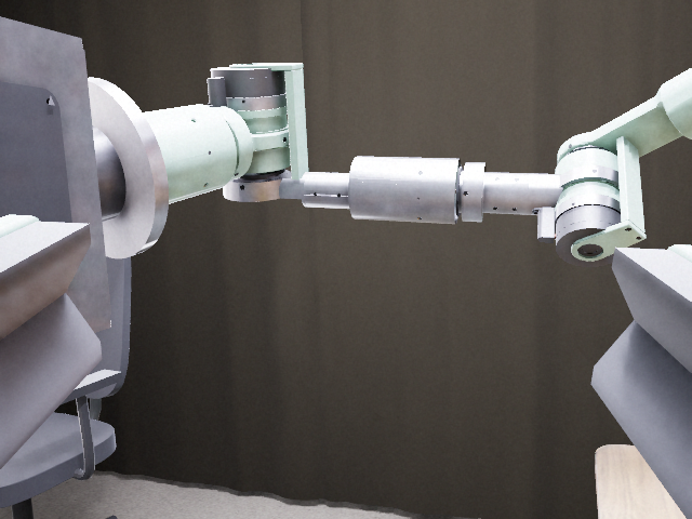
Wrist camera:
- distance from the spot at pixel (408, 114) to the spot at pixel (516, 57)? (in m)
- Around 0.361 m, point to point.
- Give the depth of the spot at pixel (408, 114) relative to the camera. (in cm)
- I'd say 191.9 cm.
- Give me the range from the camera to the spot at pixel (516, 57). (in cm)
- Somewhere near 179.2 cm.
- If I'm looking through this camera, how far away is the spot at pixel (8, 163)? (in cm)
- Depth: 38.9 cm.
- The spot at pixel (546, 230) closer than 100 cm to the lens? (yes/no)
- yes
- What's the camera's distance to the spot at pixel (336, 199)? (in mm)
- It's 699 mm away.
